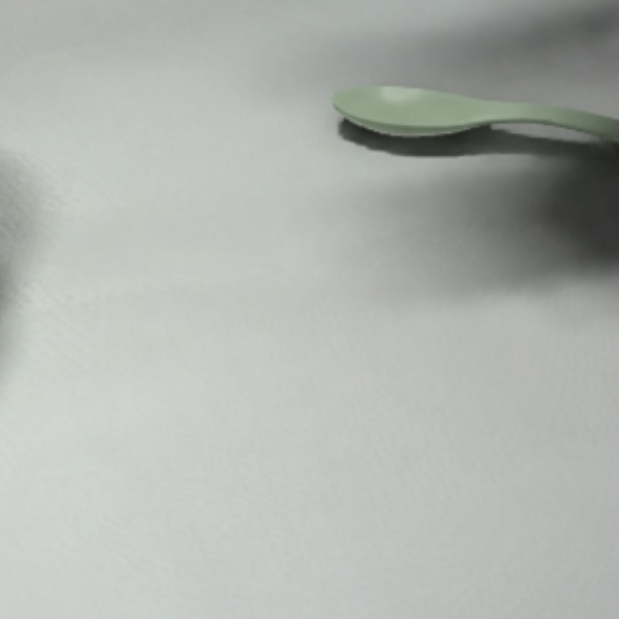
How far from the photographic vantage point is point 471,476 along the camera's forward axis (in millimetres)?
288

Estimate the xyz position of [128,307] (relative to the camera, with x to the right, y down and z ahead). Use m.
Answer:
(-0.061, -0.001, 0.349)

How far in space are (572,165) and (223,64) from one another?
0.557ft

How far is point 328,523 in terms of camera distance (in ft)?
0.911

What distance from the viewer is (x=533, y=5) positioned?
0.506 meters

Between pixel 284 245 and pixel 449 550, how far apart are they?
13.8 cm

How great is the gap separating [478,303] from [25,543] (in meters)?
0.159

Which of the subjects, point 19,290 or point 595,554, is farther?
point 19,290

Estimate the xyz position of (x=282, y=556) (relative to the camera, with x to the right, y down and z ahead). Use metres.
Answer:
(-0.007, 0.063, 0.270)

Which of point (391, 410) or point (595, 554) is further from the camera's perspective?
point (391, 410)

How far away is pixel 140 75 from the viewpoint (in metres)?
0.475

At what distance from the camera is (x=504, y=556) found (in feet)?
0.878

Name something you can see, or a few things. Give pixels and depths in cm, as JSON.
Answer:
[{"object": "green spoon", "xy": [381, 110], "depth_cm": 42.7}]

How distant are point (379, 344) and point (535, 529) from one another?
0.080 meters

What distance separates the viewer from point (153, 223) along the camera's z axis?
1.263ft

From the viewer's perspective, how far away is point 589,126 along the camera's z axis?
1.285 ft

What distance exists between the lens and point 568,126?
0.393 metres
